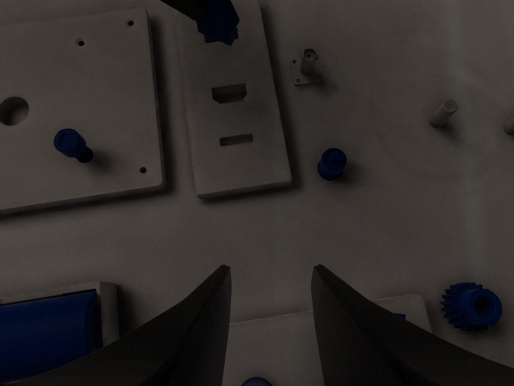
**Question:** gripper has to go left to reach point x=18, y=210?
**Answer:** yes

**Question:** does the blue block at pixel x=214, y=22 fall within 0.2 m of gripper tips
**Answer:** yes

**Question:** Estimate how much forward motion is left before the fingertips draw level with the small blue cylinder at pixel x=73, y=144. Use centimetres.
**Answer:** 8.0 cm

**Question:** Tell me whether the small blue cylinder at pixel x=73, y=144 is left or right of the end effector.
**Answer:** left

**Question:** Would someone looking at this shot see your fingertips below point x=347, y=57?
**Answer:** yes

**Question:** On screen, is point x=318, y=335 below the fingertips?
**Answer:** yes

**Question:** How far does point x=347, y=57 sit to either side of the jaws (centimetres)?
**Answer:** 4.6 cm to the right

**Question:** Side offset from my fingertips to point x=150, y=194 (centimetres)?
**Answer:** 6.2 cm to the left

